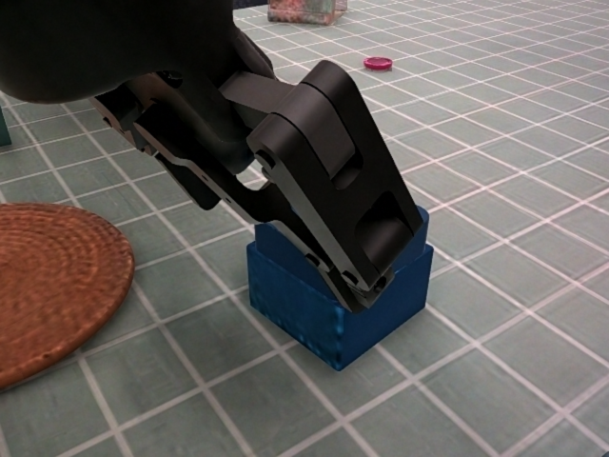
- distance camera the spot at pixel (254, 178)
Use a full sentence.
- Seen from the camera, the spot at pixel (254, 178) lies at a depth of 40.7 centimeters.
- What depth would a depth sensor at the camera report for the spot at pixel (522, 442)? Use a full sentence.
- The camera sees the spot at pixel (522, 442) at a depth of 23.0 centimeters.
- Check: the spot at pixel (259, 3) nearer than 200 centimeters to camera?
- Yes.
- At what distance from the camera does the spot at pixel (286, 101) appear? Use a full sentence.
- The spot at pixel (286, 101) is at a depth of 12.4 centimeters.
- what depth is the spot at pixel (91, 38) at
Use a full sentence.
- Along the camera's viewing axis, the spot at pixel (91, 38) is 11.9 centimeters out.
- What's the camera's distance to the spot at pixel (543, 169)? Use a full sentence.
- The spot at pixel (543, 169) lies at roughly 41.8 centimeters from the camera.
